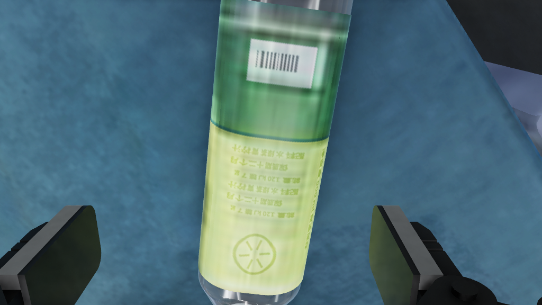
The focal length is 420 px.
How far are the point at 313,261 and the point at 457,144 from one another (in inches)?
4.60

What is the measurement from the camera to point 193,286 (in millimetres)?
282

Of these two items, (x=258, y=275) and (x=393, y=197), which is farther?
(x=393, y=197)

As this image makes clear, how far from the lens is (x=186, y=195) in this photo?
0.851 feet

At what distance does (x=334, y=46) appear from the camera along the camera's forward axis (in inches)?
7.02

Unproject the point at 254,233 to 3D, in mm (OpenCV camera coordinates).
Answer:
(-8, 39, 201)

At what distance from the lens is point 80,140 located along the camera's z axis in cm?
24.8

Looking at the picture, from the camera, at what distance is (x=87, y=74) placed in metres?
0.235

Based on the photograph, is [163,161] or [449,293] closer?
[449,293]

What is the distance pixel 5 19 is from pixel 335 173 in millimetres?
205

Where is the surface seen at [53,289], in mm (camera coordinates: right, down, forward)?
(-54, 34, 103)

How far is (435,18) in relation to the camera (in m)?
0.225

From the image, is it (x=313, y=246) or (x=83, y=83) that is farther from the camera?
(x=313, y=246)

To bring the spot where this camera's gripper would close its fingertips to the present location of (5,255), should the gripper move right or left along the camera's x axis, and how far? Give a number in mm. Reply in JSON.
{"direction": "left", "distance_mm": 56}

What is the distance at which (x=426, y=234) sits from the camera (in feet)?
0.376

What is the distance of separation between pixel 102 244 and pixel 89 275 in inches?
6.26

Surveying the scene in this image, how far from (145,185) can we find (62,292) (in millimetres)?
152

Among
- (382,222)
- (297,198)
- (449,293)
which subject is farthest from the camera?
(297,198)

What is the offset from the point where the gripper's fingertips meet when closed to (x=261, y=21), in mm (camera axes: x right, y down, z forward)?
(8, -76, 34)

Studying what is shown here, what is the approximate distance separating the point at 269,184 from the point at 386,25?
110mm

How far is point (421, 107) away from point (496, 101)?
0.143 feet

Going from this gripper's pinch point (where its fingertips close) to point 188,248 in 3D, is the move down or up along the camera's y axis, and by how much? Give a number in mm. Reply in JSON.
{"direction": "down", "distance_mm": 40}

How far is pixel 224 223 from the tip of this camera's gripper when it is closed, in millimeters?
68

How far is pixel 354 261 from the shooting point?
275mm

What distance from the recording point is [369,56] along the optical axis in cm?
23.2

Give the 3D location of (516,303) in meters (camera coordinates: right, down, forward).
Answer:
(0.170, 0.104, 0.286)

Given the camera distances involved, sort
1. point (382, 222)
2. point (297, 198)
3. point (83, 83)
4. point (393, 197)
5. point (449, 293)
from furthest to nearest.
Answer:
point (393, 197) → point (83, 83) → point (297, 198) → point (382, 222) → point (449, 293)
